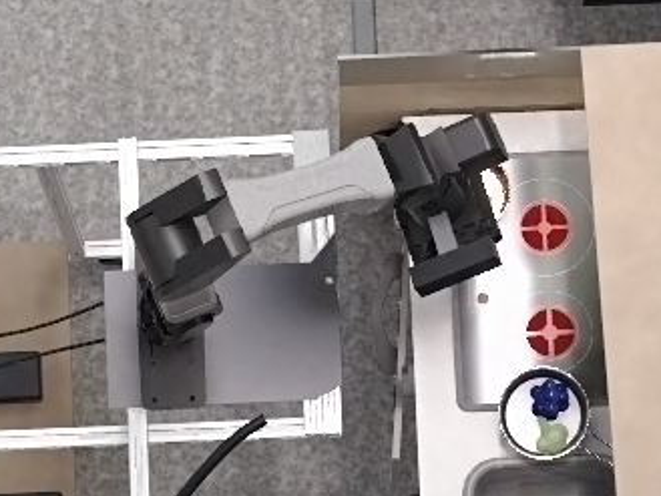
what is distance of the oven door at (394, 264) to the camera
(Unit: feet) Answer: 15.3 feet
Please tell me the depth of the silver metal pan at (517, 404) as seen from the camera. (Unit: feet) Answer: 14.6 feet
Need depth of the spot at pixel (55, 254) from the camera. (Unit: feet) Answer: 16.7 feet
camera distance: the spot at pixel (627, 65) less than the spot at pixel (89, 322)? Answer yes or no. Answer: yes
